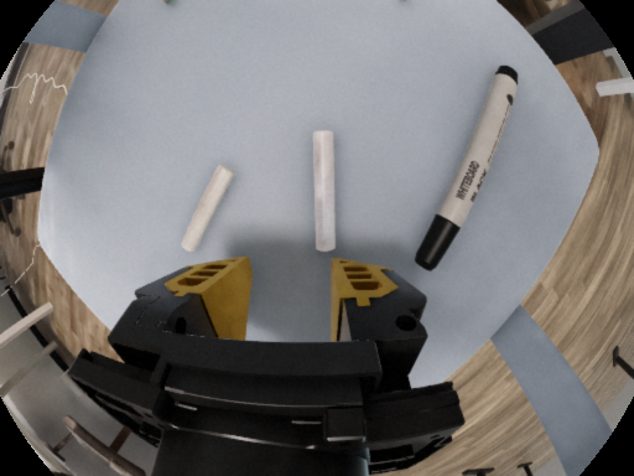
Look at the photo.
Prompt: How much distance lies between the white marker seen at (498, 115) and the white cylindrical stick seen at (323, 189), point to point?
A. 37.3 inches
B. 18.2 inches
C. 8.9 inches
D. 4.3 inches
Response: D. 4.3 inches

Prompt: Tell me if the point at (383, 117) is nearer to the camera than 3 inches.
A. No
B. Yes
Response: A. No

Prompt: Compare the depth of the white cylindrical stick seen at (323, 189) and the point at (398, 280). Which is farther?
A. the point at (398, 280)
B. the white cylindrical stick seen at (323, 189)
Response: B. the white cylindrical stick seen at (323, 189)

Prompt: depth from camera for the white marker seen at (498, 115)
A. 8.0 inches
B. 3.9 inches
Response: B. 3.9 inches

Prompt: How far into the scene is the point at (492, 97), counting from the camera?
A. 1.9 inches
B. 0.9 inches
C. 0.4 inches
D. 3.9 inches
Response: D. 3.9 inches

Prompt: What depth would a depth sensor at the camera report for the point at (512, 301)?
A. 8.1 inches
B. 4.0 inches
C. 5.7 inches
D. 2.8 inches
Response: C. 5.7 inches

Prompt: The point at (138, 220) closer than 9 inches to the lens?
A. Yes
B. No
Response: A. Yes

